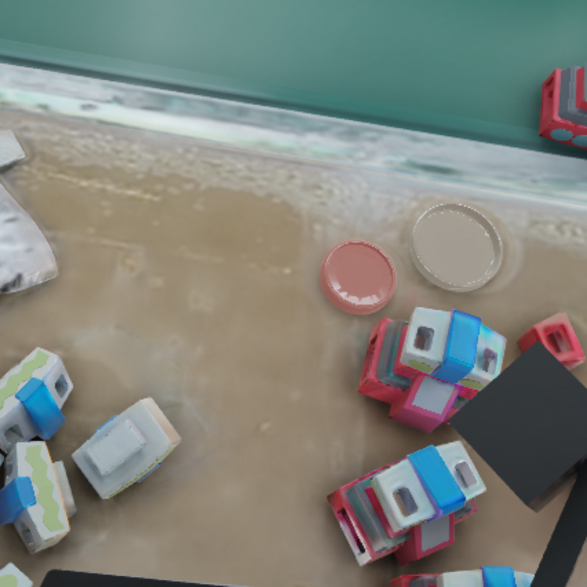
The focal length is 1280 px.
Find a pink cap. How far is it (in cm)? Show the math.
Position in the image: (364, 274)
Edge pixels: (330, 249), (384, 304)
Size in the image = sqrt((384 - 330)^2 + (304 - 249)^2) = 77 px
True size ≈ 3.2 cm
Depth = focal length * true size / size in the image = 1280 * 3.2 / 77 = 53.2 cm
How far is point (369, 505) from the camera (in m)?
0.478
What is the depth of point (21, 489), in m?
0.459
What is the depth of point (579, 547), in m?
0.252
